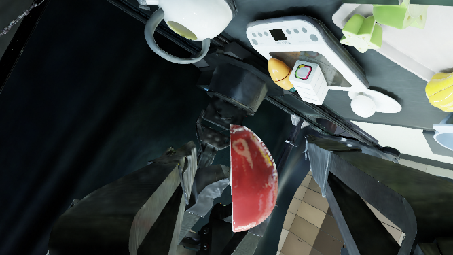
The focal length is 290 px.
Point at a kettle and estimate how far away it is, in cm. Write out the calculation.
Position in the image: (175, 1)
Opposite edges: (144, 29), (236, 8)
Span in the image = √((236 − 144)² + (29 − 8)²) = 94 px
Physical span ≈ 14.6 cm
Depth = focal length × physical span / span in the image = 290 × 14.6 / 94 = 45.0 cm
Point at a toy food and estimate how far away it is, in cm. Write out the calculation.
Position in the image: (248, 159)
Opposite edges: (252, 131), (255, 225)
Span in the image = √((255 − 252)² + (225 − 131)²) = 94 px
Physical span ≈ 4.7 cm
Depth = focal length × physical span / span in the image = 290 × 4.7 / 94 = 14.5 cm
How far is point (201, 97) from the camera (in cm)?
84.2
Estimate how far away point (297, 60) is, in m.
0.460
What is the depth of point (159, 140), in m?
0.829
